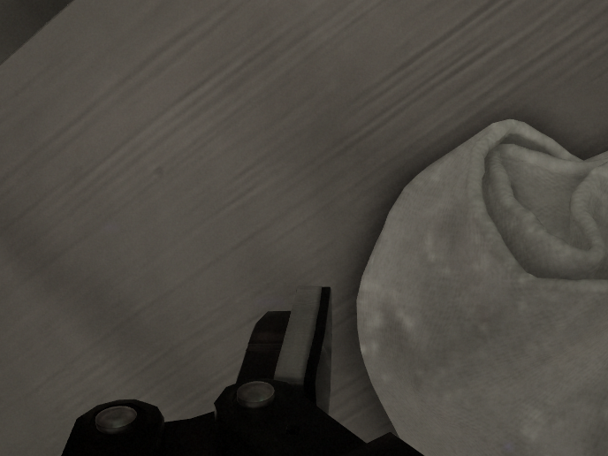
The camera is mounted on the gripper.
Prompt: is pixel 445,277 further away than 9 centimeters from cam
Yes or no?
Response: Yes

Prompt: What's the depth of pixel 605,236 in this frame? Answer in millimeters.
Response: Around 188 millimeters

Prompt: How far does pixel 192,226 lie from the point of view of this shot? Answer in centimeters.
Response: Around 22.7 centimeters

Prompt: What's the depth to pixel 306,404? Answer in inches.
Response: Around 4.3 inches

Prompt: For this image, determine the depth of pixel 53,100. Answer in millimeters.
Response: Around 218 millimeters

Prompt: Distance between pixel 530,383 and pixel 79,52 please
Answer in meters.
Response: Around 0.143 meters

